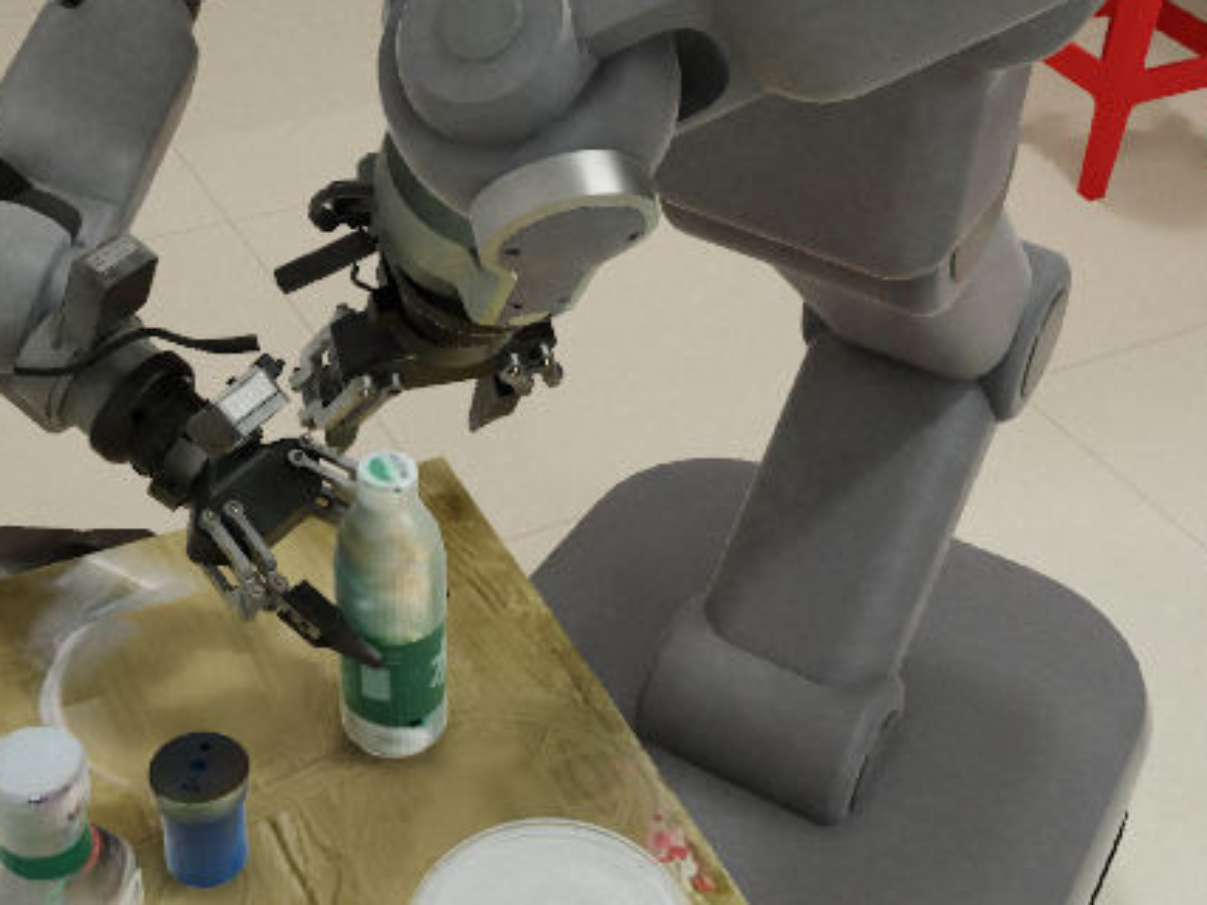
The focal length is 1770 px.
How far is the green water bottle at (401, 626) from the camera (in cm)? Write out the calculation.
Real size ~ 5.0 cm
Endpoints: (350, 626), (445, 626)
Apparent size = 445 - 350 = 95 px
Distance from the camera = focal length * real size / apparent size = 1770 * 5.0 / 95 = 93.2 cm
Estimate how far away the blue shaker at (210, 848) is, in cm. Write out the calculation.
Real size ~ 4.0 cm
Endpoints: (167, 854), (248, 843)
Apparent size = sqrt((248 - 167)**2 + (854 - 843)**2) = 82 px
Distance from the camera = focal length * real size / apparent size = 1770 * 4.0 / 82 = 86.3 cm
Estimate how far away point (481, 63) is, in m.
0.517
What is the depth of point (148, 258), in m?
0.918
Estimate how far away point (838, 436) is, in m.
1.480
